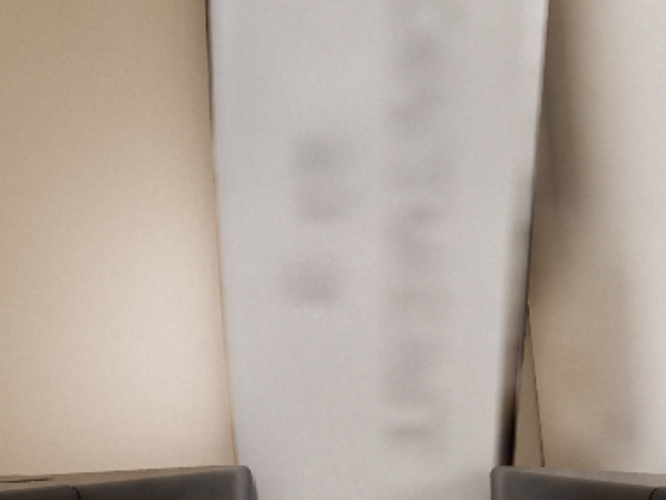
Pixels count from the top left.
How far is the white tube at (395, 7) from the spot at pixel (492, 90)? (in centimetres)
about 1.3 cm

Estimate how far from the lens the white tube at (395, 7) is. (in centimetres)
about 13.5 cm

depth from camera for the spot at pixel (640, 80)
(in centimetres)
about 13.9 cm

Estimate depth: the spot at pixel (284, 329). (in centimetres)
about 13.2 cm

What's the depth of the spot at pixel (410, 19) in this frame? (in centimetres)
about 13.5 cm

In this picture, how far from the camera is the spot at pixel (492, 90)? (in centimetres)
about 13.5 cm

